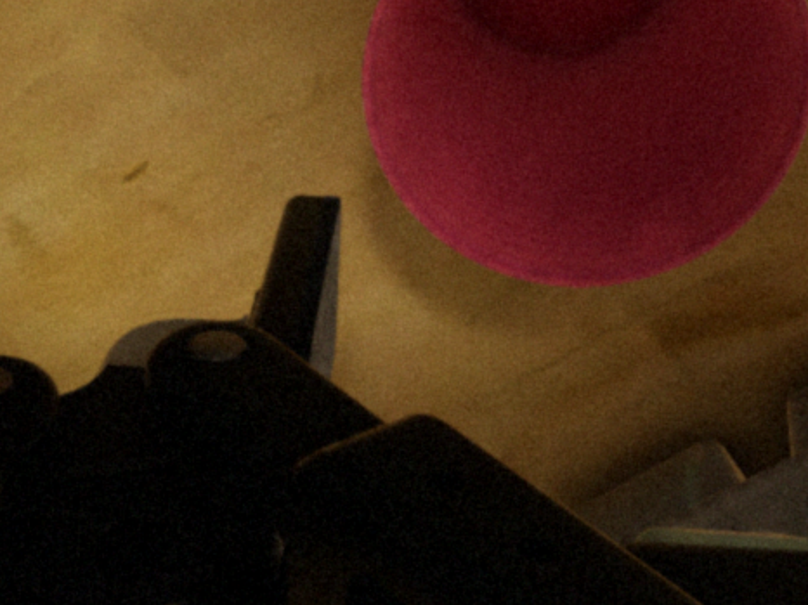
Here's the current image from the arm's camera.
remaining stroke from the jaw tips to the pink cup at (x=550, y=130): 10.9 cm
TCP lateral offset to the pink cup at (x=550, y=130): 0.9 cm left
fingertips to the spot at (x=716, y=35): 10.6 cm
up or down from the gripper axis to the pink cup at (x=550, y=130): down
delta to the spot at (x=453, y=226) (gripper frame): 2.9 cm left, then 2.5 cm down, then 6.0 cm forward
